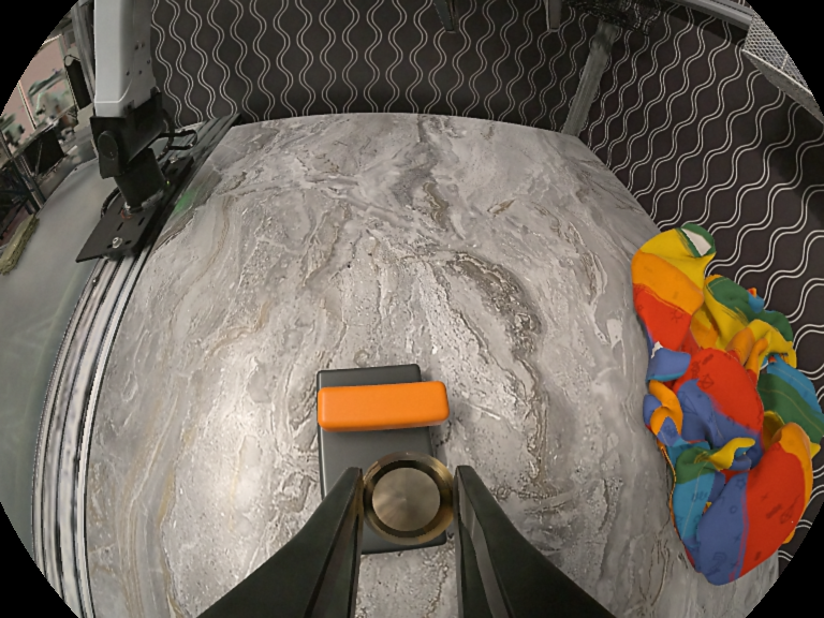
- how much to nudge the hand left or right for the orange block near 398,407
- left: 5 millimetres
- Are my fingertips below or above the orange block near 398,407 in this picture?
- below
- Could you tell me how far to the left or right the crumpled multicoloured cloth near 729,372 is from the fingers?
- right: 270 millimetres
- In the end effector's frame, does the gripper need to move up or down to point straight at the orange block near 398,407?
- down
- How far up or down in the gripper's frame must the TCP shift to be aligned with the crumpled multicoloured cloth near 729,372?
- down: 26 millimetres
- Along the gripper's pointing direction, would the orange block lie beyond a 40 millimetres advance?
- yes
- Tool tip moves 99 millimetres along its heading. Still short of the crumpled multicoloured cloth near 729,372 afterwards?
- no
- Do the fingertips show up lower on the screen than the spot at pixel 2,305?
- yes
